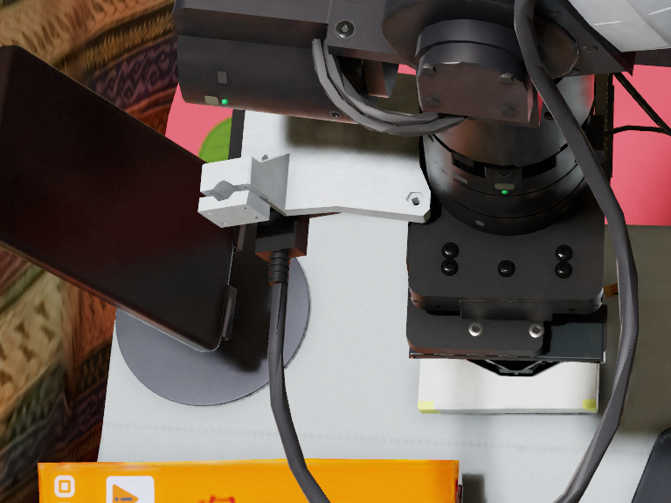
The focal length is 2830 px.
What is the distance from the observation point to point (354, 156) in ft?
3.13

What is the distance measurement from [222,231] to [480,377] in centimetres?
11.9

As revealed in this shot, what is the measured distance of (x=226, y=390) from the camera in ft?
3.79

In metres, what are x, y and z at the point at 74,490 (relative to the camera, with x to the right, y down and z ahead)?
(-0.103, 0.095, 1.121)

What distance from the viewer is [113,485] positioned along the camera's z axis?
44.06 inches

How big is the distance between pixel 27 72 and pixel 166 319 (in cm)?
12.0

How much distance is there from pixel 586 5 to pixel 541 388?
0.37 m

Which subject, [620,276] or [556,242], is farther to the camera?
[556,242]

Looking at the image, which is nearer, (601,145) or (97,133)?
(601,145)

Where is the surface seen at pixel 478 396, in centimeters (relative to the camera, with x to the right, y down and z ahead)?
(5.7, 5.8, 113.0)

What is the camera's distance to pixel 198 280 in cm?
110.4

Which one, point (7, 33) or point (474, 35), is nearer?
point (474, 35)

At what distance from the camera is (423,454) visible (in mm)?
1134

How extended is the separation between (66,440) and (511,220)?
33.5 cm

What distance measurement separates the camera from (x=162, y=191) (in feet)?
3.57

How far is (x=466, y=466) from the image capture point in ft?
3.70

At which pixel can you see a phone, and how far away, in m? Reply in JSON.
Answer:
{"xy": [48, 187], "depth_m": 1.027}

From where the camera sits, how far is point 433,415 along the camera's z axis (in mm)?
1139
